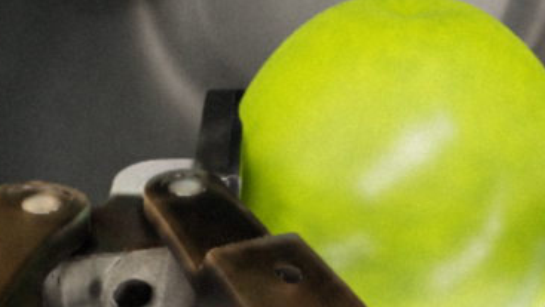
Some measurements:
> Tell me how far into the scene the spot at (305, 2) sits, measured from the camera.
Roughly 7.8 inches.
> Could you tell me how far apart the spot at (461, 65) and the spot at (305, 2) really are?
Straight line: 3.3 inches.
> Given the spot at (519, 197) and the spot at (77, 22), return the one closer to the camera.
The spot at (519, 197) is nearer.
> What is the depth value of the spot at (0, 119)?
Looks like 6.5 inches.
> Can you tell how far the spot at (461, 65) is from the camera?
Looks like 4.7 inches.
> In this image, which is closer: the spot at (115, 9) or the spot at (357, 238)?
The spot at (357, 238).
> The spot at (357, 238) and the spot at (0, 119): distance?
It comes to 3.3 inches.
